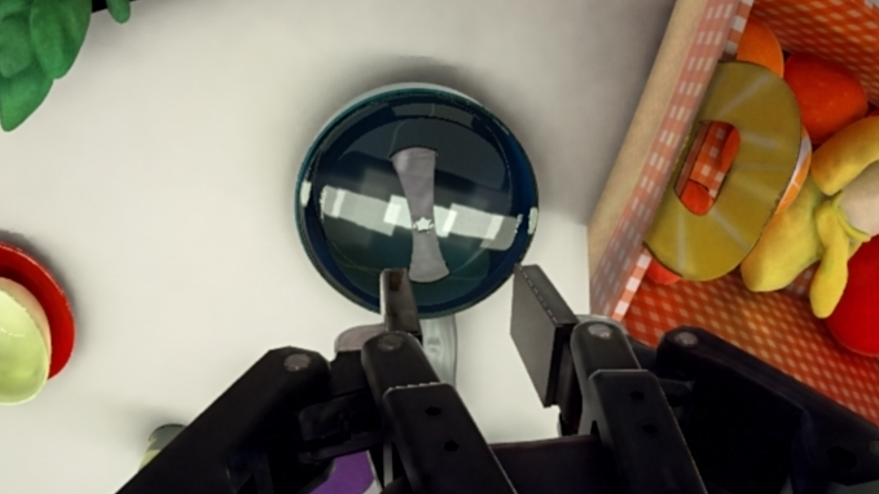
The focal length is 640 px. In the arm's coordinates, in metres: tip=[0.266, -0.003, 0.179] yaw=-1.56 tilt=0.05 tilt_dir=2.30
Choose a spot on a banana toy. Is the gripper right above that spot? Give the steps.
Banana toy: at (826, 228)
Where the gripper would land: (423, 178)
Offset right in the image ≈ 0.198 m
Offset up in the image ≈ -0.014 m
Image right, in the arm's axes = (cos(yaw), sin(yaw)) = (cos(-1.56), sin(-1.56)) = (0.011, -1.000)
Image up, in the arm's axes = (-sin(yaw), cos(yaw)) = (1.000, 0.011)
Move = offset right · image right + offset up · image up = 0.198 · (0.011, -1.000) + (-0.014) · (1.000, 0.011) = (-0.012, -0.198) m
Target = tip + move = (0.266, -0.003) + (-0.012, -0.198) = (0.254, -0.201) m
Length of the move = √((-0.012)² + (-0.198)²) = 0.198 m
Lined up (within 0.02 m)? 0.198 ≥ 0.02, so no
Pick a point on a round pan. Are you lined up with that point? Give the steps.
Round pan: at (466, 237)
Where the gripper would land: (423, 178)
Offset right in the image ≈ 0.021 m
Offset up in the image ≈ -0.030 m
Image right, in the arm's axes = (cos(yaw), sin(yaw)) = (cos(-1.56), sin(-1.56)) = (0.011, -1.000)
Image up, in the arm's axes = (-sin(yaw), cos(yaw)) = (1.000, 0.011)
Move = offset right · image right + offset up · image up = 0.021 · (0.011, -1.000) + (-0.030) · (1.000, 0.011) = (-0.030, -0.021) m
Target = tip + move = (0.266, -0.003) + (-0.030, -0.021) = (0.236, -0.024) m
Length of the move = √((-0.030)² + (-0.021)²) = 0.037 m
Lined up (within 0.02 m)? 0.037 ≥ 0.02, so no
